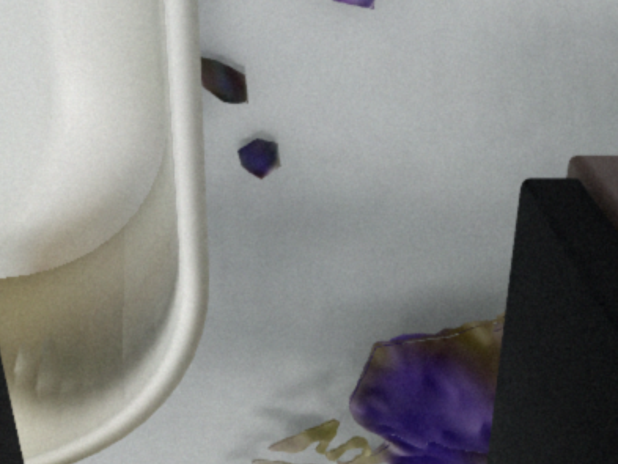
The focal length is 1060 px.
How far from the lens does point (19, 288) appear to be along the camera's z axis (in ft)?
0.732

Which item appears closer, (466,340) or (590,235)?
(590,235)

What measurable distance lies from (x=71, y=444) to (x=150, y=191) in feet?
0.178

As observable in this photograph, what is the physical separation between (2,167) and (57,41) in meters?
0.032

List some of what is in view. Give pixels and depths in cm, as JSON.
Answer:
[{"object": "loose dark purple petal", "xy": [261, 159], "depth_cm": 21.5}]

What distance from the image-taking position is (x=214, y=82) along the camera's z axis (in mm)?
205

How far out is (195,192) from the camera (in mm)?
156

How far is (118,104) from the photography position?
8.24 inches

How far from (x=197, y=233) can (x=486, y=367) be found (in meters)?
0.092

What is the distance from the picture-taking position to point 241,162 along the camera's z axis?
218 millimetres

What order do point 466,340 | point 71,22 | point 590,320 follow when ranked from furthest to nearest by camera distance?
point 466,340, point 71,22, point 590,320

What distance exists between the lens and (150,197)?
0.212 metres

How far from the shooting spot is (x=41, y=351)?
20.8cm

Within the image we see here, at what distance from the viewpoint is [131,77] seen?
206 mm

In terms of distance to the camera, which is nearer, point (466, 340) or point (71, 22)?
point (71, 22)

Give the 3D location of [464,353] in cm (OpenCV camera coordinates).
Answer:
(3.3, 2.6, 23.0)

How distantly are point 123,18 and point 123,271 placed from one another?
4.9 cm

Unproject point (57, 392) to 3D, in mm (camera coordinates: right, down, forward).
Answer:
(-47, 30, 198)
